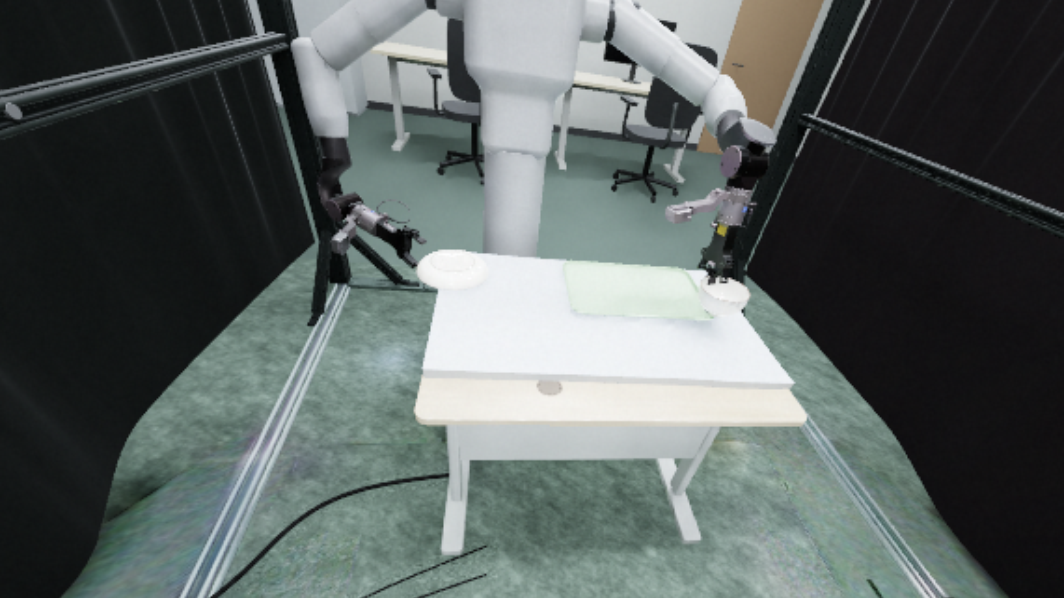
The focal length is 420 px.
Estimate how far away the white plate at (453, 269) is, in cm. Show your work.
True span ≈ 17.3 cm
Opposite edges: (416, 270), (487, 270)
Apparent span = 487 − 416 = 71 px
Distance = focal length × true span ÷ apparent span = 420 × 17.3 ÷ 71 = 102.3 cm
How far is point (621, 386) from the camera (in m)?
0.876
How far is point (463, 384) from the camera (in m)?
0.815
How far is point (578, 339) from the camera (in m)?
0.941
